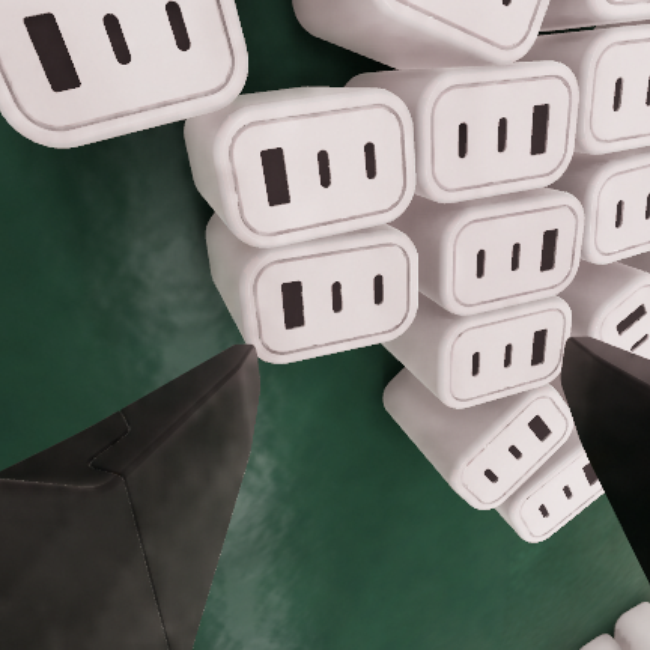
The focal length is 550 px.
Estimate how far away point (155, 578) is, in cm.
6.8
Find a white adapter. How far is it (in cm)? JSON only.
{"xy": [632, 75], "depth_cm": 13.7}
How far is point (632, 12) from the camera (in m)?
0.130
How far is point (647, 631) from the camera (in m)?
0.335
